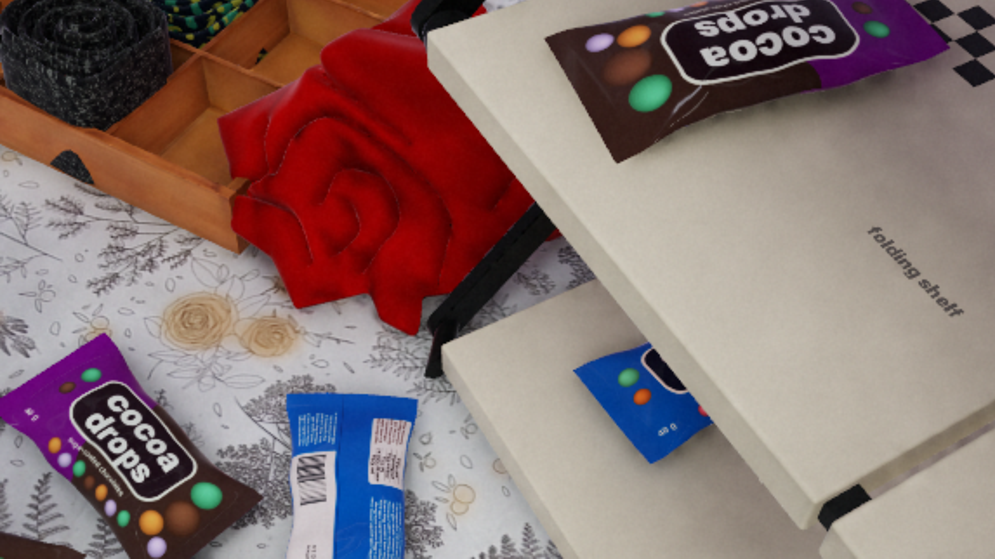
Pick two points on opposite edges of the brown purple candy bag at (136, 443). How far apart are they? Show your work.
True span ~ 5.4 cm
Opposite edges: (81, 493), (168, 415)
Span in the image = sqrt((168 - 81)**2 + (493 - 415)**2) = 117 px
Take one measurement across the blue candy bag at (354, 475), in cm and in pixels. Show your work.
True span ~ 5.5 cm
Opposite edges: (290, 475), (404, 476)
Span in the image = sqrt((404 - 290)**2 + (476 - 475)**2) = 114 px
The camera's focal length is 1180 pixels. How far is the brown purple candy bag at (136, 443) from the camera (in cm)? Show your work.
Distance = focal length * true span / span in the image = 1180 * 5.4 / 117 = 54.5 cm
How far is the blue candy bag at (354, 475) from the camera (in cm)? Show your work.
Distance = focal length * true span / span in the image = 1180 * 5.5 / 114 = 56.9 cm
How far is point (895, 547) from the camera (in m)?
0.322
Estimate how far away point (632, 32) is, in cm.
43.8
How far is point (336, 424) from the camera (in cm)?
59.0
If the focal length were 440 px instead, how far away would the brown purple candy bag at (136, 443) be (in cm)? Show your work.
Distance = focal length * true span / span in the image = 440 * 5.4 / 117 = 20.3 cm
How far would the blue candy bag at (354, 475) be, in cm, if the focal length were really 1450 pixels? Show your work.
Distance = focal length * true span / span in the image = 1450 * 5.5 / 114 = 70.0 cm
